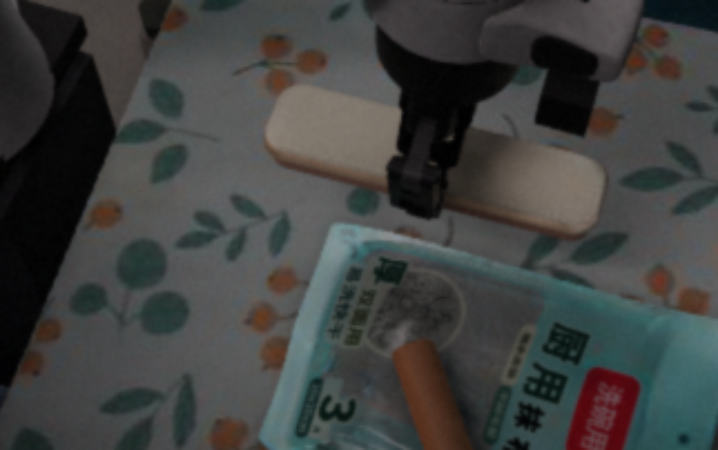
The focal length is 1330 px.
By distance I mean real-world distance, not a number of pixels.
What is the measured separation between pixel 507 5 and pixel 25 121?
42.8 centimetres

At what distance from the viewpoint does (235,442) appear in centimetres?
81.4

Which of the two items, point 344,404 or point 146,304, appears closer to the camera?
point 344,404

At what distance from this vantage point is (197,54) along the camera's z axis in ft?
3.148

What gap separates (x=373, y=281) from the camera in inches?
33.50

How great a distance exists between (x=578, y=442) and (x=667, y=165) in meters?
0.225

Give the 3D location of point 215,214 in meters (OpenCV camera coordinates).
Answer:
(-0.093, -0.006, 0.894)

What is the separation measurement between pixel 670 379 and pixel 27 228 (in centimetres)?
44.5

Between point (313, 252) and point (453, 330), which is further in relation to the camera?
point (313, 252)

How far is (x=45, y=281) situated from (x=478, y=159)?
378mm

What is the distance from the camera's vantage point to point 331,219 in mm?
891

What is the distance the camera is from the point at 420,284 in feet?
2.749

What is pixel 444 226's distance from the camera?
34.91 inches

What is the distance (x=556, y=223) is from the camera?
745mm

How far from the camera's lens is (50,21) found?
953mm

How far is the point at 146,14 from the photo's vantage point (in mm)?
1812

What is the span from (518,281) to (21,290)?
0.371 m

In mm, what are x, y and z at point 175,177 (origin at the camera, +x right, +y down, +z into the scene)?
(-120, -31, 909)

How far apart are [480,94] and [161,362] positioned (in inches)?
11.88

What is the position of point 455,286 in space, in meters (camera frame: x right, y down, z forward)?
(0.061, 0.039, 0.838)

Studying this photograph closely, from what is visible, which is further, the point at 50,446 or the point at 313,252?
the point at 313,252
